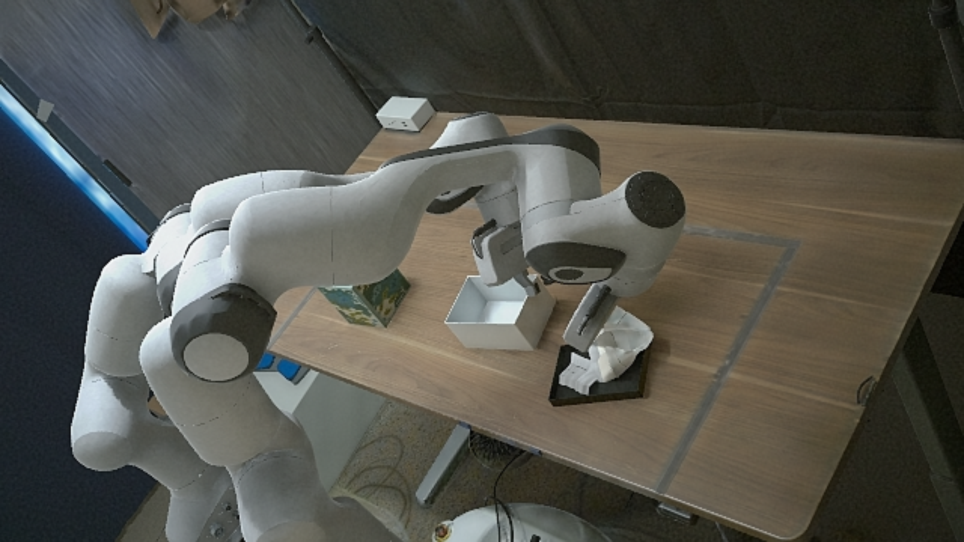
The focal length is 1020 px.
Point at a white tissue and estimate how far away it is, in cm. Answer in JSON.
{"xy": [630, 339], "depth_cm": 167.6}
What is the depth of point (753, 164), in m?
1.836
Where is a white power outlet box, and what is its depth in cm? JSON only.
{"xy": [410, 116], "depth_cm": 247.8}
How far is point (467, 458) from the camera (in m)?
2.938
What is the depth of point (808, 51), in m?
1.673
